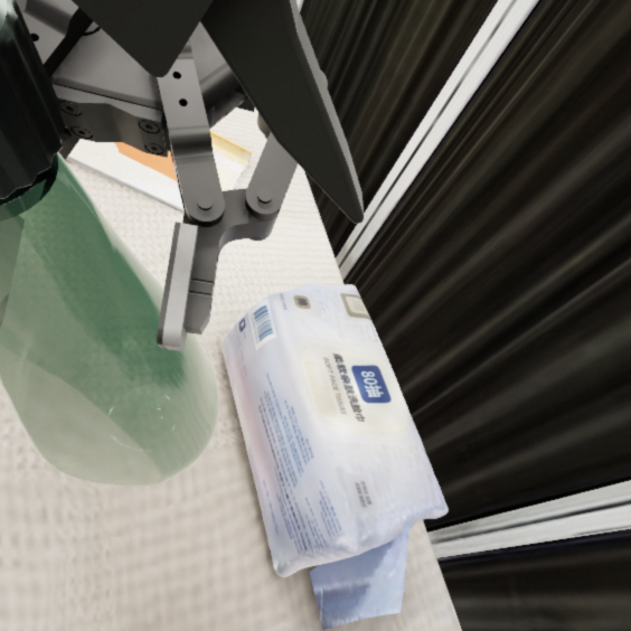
[request] Estimate the camera's range to point (272, 543). Measure in millimetres.
[reply] 286 mm
[request] Tell me the depth offset from point (115, 129) to the blue tissue pack at (294, 346). Measure in millimetres.
[reply] 155 mm
[request] Please tell me the depth of point (94, 111) as seen from the camera. Measure in millimetres.
[reply] 128 mm
[request] is point (69, 58) closer than 200 mm to the camera
[reply] Yes
[request] Point (69, 58) and the blue tissue pack at (294, 346): distance in millimetres?
[reply] 205 mm
